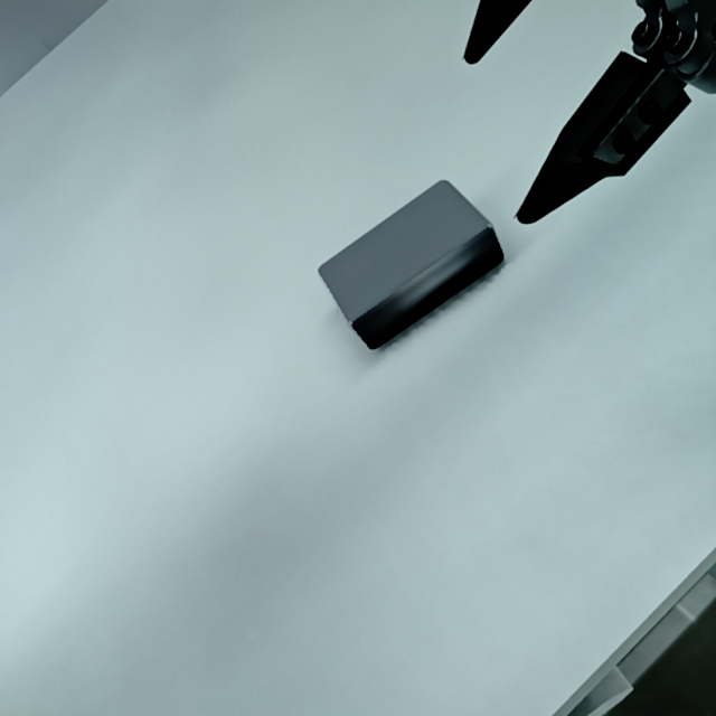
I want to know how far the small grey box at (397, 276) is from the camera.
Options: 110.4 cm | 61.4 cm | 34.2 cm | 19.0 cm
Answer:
34.2 cm
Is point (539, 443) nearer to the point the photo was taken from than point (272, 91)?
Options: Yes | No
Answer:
Yes
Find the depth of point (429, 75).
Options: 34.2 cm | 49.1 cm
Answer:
49.1 cm
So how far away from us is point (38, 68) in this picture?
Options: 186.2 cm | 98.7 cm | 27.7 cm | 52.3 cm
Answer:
98.7 cm
